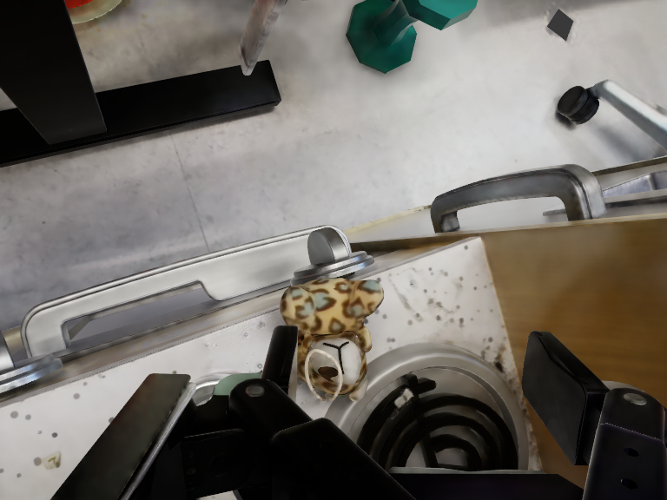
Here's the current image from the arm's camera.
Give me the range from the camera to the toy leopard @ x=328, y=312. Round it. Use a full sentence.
The distance from the camera to the toy leopard @ x=328, y=312 is 9 inches.

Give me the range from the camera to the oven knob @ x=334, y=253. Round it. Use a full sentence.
The distance from the camera to the oven knob @ x=334, y=253 is 12 inches.

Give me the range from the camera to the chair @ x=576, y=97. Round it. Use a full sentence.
The distance from the camera to the chair @ x=576, y=97 is 40 inches.

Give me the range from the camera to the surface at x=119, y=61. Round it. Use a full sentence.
The distance from the camera to the surface at x=119, y=61 is 30 inches.

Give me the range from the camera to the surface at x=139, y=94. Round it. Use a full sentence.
The distance from the camera to the surface at x=139, y=94 is 29 inches.

